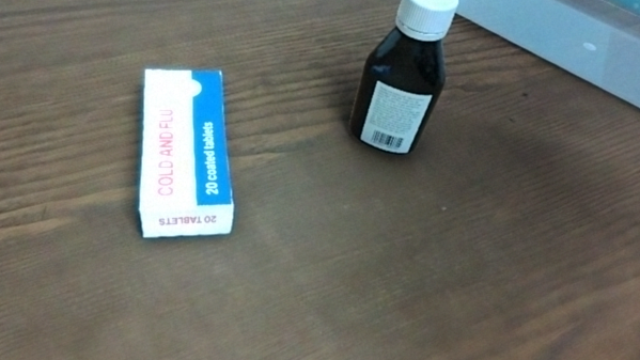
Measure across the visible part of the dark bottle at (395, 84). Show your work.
Real span: about 5.0 cm
Endpoints: (361, 75), (438, 97)
Span in pixels = sqrt((438 - 361)^2 + (97 - 75)^2) = 80 px
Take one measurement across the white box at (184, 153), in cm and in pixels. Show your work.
Real span: about 4.8 cm
Endpoints: (143, 153), (226, 153)
Span in pixels = 226 - 143 = 83 px
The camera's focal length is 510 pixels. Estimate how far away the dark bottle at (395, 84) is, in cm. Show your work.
Distance = focal length * real span / span in pixels = 510 * 5.0 / 80 = 31.9 cm
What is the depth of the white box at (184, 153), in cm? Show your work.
Distance = focal length * real span / span in pixels = 510 * 4.8 / 83 = 29.5 cm
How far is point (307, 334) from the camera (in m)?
0.264
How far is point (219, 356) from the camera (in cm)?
25.3
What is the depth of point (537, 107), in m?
0.405
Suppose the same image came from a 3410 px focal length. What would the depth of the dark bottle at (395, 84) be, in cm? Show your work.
Distance = focal length * real span / span in pixels = 3410 * 5.0 / 80 = 213.1 cm
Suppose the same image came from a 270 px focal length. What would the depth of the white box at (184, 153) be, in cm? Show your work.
Distance = focal length * real span / span in pixels = 270 * 4.8 / 83 = 15.6 cm
